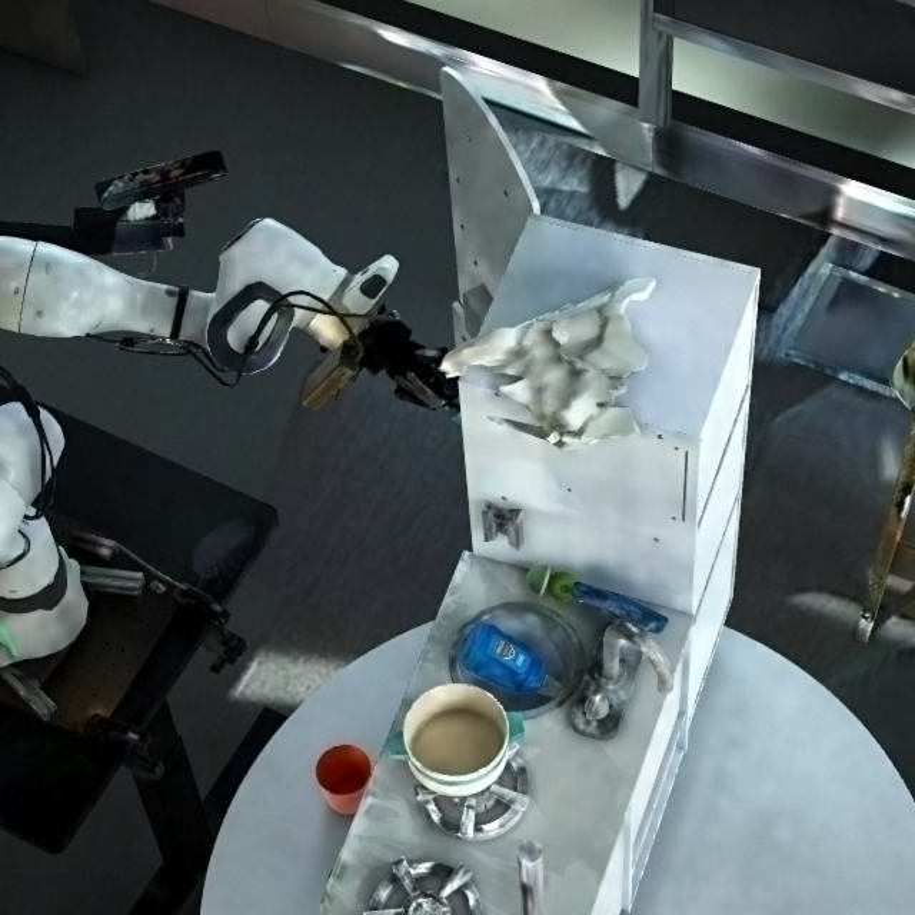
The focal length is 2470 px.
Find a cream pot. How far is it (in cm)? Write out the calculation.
Pixel: (472, 734)
Endpoints: (421, 783), (490, 695)
Apparent size = √((490 - 421)² + (783 - 695)²) = 112 px
Real size ≈ 13.2 cm
Depth = focal length · real size / apparent size = 2470 · 13.2 / 112 = 291.1 cm
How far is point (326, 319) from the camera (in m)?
2.899
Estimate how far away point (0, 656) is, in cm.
343.5
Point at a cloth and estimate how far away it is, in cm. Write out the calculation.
Pixel: (561, 389)
Endpoints: (543, 315), (591, 444)
Apparent size = √((591 - 543)² + (444 - 315)²) = 138 px
Real size ≈ 15.9 cm
Depth = focal length · real size / apparent size = 2470 · 15.9 / 138 = 284.6 cm
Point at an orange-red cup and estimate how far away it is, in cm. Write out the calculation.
Pixel: (348, 781)
Endpoints: (330, 803), (353, 746)
Apparent size = √((353 - 330)² + (803 - 746)²) = 61 px
Real size ≈ 8.4 cm
Depth = focal length · real size / apparent size = 2470 · 8.4 / 61 = 340.1 cm
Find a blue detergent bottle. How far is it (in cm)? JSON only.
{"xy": [523, 671], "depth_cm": 301.4}
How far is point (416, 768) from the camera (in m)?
2.878
